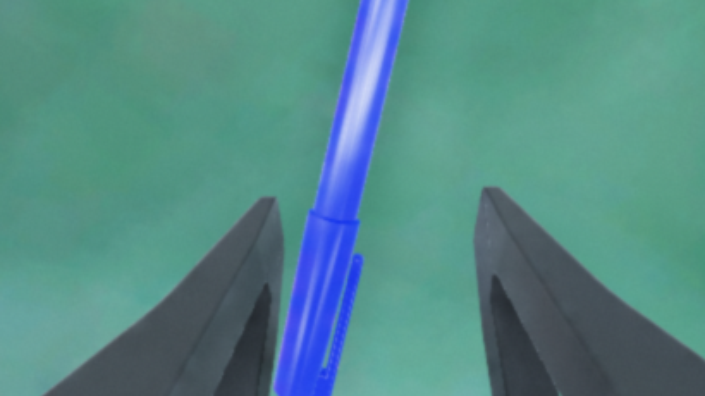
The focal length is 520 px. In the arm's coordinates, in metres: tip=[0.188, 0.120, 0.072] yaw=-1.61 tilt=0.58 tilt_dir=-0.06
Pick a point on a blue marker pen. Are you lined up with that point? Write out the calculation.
Blue marker pen: pixel (370, 88)
Spot straight below the gripper: (375, 186)
Gap right in the image ≈ -0.002 m
Gap up in the image ≈ 0.023 m
Image right, in the arm's axes = (cos(yaw), sin(yaw)) = (cos(-1.61), sin(-1.61)) = (-0.039, -0.999)
Image up, in the arm's axes = (-sin(yaw), cos(yaw)) = (0.999, -0.039)
Move = gap right * image right + gap up * image up = -0.002 * (-0.039, -0.999) + 0.023 * (0.999, -0.039) = (0.023, 0.001) m
New position = tip + move = (0.188, 0.120) + (0.023, 0.001) = (0.211, 0.121) m
Length of the move = sqrt(0.023^2 + 0.001^2) = 0.023 m
Lined up (within 0.02 m)? 0.023 >= 0.02, so no
